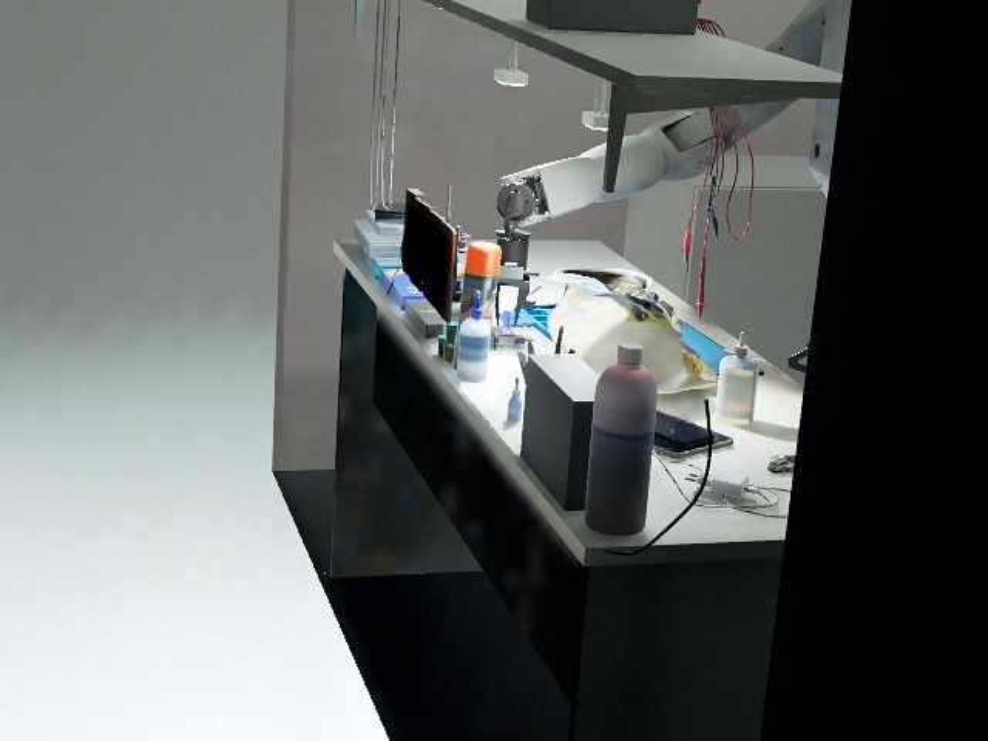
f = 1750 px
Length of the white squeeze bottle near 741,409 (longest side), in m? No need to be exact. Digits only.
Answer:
0.1
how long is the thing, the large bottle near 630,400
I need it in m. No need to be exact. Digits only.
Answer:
0.2
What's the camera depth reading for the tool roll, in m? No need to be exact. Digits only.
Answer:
2.9
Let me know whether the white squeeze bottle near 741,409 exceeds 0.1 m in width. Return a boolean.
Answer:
false
